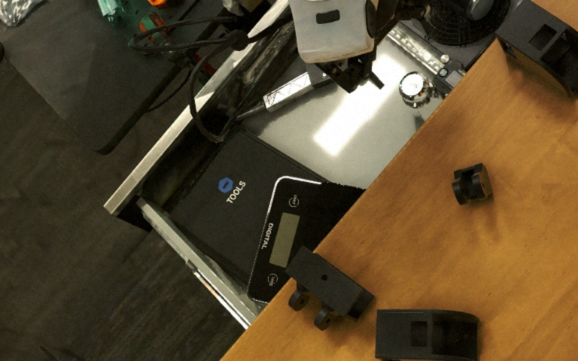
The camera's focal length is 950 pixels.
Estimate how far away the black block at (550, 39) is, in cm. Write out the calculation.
Physical size ~ 5.8 cm
Endpoints: (529, 70), (563, 21)
Apparent size = sqrt((563 - 529)**2 + (70 - 21)**2) = 60 px
Distance = focal length * physical size / apparent size = 950 * 5.8 / 60 = 91.8 cm
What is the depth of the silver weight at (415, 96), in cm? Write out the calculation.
Physical size ~ 3.9 cm
Endpoints: (407, 105), (431, 81)
Apparent size = sqrt((431 - 407)**2 + (105 - 81)**2) = 34 px
Distance = focal length * physical size / apparent size = 950 * 3.9 / 34 = 109.0 cm
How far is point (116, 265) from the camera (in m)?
2.188
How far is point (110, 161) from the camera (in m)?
2.287
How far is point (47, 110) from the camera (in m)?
2.419
